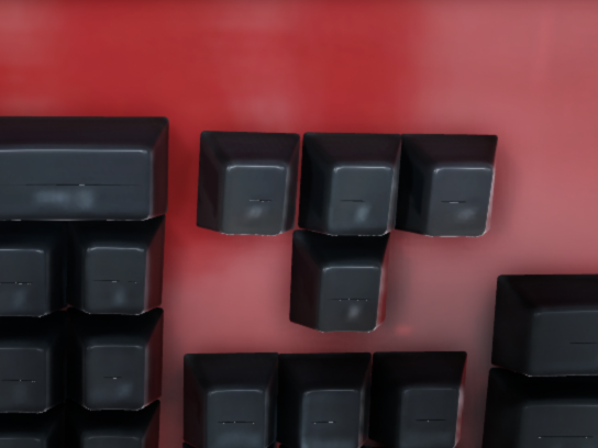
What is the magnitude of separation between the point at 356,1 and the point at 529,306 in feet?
0.213

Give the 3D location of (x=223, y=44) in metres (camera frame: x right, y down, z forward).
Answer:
(-0.014, -0.033, 0.228)

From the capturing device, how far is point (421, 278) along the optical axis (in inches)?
9.66

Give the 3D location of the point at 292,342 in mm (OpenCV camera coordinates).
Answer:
(-1, 23, 245)

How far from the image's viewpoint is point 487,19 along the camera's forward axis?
23.4cm

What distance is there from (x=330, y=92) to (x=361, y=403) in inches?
2.31

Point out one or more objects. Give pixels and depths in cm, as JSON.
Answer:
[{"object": "keycap", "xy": [543, 322], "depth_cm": 24.0}]

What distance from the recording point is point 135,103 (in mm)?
228

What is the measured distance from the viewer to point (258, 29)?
22.8 cm

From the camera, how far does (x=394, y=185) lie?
0.231 metres

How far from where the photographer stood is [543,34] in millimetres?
236

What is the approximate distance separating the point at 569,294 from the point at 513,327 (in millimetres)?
12

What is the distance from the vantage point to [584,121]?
0.793 feet

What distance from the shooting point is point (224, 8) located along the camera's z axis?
22.6 centimetres
